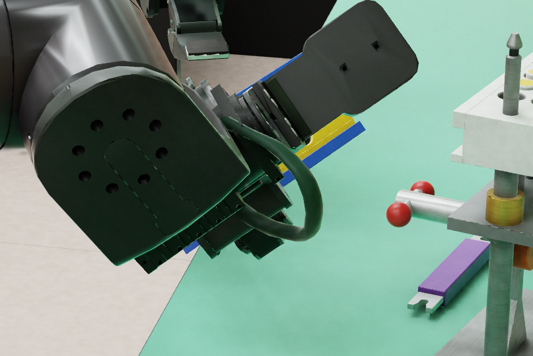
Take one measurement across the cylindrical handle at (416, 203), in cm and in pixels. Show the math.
Real span ~ 4.4 cm
Endpoints: (390, 205), (460, 200)
Apparent span = sqrt((460 - 390)**2 + (205 - 200)**2) = 70 px
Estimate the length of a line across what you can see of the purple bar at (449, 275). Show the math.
Real span ~ 2.3 cm
Endpoints: (438, 265), (461, 287)
Apparent span = sqrt((461 - 438)**2 + (287 - 265)**2) = 32 px
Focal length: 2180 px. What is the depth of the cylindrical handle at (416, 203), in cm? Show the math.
Distance = focal length * real span / apparent span = 2180 * 4.4 / 70 = 137.0 cm
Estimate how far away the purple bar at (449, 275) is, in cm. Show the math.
Distance = focal length * real span / apparent span = 2180 * 2.3 / 32 = 156.7 cm
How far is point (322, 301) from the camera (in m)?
1.477
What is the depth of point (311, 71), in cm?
112.8
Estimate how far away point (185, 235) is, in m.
1.078
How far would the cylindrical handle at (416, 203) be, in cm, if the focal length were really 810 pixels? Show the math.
Distance = focal length * real span / apparent span = 810 * 4.4 / 70 = 50.9 cm
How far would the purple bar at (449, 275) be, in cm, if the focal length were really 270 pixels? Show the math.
Distance = focal length * real span / apparent span = 270 * 2.3 / 32 = 19.4 cm
